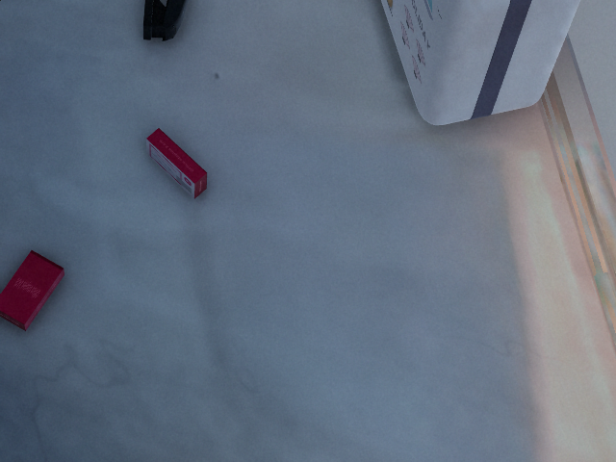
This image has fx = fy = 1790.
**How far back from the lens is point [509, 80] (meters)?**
1.70m.

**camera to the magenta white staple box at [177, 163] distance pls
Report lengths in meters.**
1.70m.

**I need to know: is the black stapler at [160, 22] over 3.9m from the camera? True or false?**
False.

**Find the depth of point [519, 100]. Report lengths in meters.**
1.74m.

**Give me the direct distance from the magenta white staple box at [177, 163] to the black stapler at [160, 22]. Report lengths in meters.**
0.16m.

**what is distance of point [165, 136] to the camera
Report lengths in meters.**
1.71m.

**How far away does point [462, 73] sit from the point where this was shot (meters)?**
1.66m.

